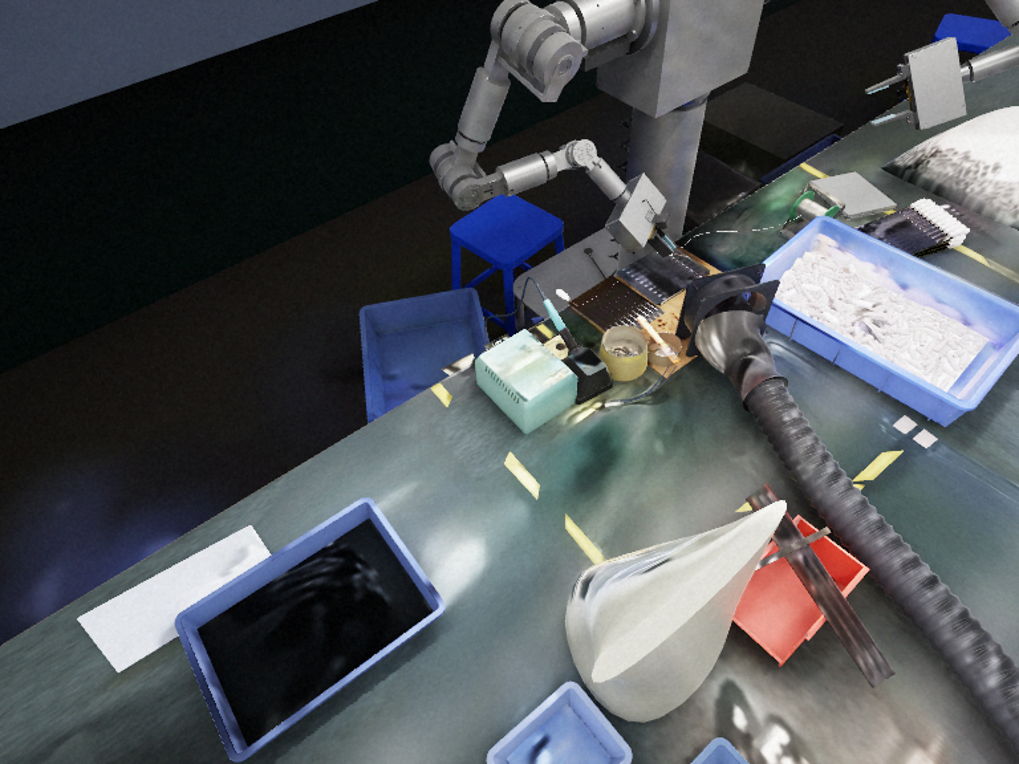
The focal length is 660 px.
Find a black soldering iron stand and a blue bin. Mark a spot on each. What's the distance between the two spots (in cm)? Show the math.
Black soldering iron stand: at (587, 390), depth: about 124.7 cm
Blue bin: at (832, 235), depth: about 144.9 cm
Offset in the image plane: about 66.0 cm
Depth offset = 144.9 - 124.7 = 20.2 cm
Straight-line distance = sqrt(offset in the image plane^2 + depth offset^2) = sqrt(66.0^2 + 20.2^2) = 69.0 cm
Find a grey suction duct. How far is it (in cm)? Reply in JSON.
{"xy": [824, 478], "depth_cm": 105.0}
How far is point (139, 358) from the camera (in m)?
2.437
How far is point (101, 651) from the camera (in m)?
1.013
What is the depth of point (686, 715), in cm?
91.3
